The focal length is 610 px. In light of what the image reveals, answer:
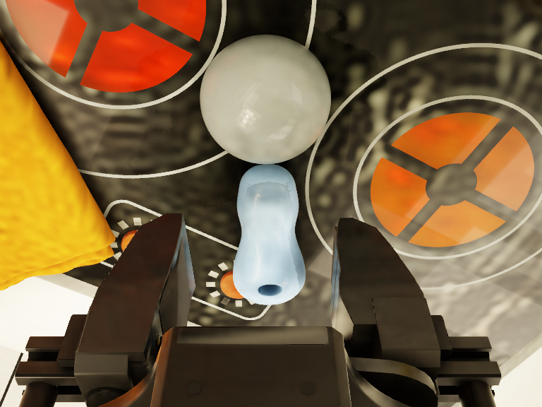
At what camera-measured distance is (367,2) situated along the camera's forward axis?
0.506 feet

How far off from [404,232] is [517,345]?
2.96 inches

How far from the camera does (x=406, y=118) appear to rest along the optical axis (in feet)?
0.571

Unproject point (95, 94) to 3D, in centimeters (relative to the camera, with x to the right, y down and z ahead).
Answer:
(-4.8, -3.0, 16.8)

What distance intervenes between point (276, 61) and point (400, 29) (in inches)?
1.35

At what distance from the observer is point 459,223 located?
197 mm

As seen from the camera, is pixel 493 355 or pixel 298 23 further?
pixel 493 355

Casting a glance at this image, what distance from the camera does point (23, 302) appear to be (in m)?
0.221

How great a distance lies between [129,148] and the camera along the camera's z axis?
7.03 inches

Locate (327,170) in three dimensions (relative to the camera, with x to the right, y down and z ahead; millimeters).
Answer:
(17, -10, 184)

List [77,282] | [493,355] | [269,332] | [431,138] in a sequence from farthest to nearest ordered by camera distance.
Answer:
[493,355], [77,282], [431,138], [269,332]

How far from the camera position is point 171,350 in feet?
0.298

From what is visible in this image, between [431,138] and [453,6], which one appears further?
[431,138]

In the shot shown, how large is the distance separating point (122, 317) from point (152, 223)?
33mm

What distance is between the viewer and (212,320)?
8.72 inches

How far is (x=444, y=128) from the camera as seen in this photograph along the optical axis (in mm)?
176

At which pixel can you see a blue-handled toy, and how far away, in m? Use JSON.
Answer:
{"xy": [258, 90], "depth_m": 0.151}

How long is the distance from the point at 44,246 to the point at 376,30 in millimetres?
116
